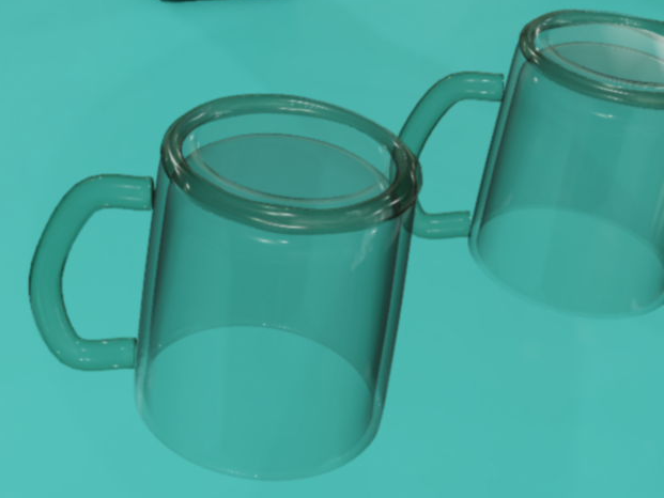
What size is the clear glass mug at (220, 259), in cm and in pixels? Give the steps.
Real span ≈ 9.0 cm
Edge pixels: (187, 460), (248, 94)
Span in the image = √((248 − 187)² + (460 − 94)²) = 371 px
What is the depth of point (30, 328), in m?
0.38
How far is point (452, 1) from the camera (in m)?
0.62
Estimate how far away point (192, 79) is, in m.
0.52
